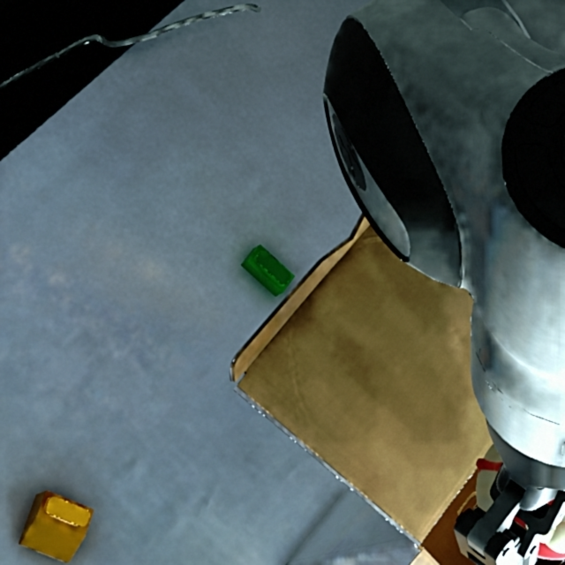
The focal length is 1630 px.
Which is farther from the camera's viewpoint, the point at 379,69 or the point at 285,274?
the point at 285,274

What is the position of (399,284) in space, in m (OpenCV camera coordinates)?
(0.067, 0.001, 0.929)

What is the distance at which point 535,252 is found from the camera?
1.735ft

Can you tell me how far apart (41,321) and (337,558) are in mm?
228

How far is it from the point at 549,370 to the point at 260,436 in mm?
470

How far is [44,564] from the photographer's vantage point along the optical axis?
95.7cm

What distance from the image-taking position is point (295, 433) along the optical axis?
2.883 feet

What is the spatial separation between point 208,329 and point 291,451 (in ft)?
0.309

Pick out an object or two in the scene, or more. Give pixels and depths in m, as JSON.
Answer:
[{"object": "twisted cord", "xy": [227, 9], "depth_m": 1.041}, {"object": "green toy block", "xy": [280, 276], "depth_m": 1.053}, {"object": "yellow toy block", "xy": [66, 523], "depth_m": 0.948}]

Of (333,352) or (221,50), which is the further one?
(221,50)

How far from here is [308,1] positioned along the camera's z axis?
1129 millimetres

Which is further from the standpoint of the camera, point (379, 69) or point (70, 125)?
point (70, 125)

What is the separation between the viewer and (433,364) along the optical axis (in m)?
0.915

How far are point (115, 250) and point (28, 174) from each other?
7.1 centimetres

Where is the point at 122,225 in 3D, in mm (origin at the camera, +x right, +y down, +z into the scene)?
(-101, -36, 1029)

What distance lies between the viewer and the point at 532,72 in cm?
54.8

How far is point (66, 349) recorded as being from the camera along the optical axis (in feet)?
3.260

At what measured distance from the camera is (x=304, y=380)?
2.925 feet
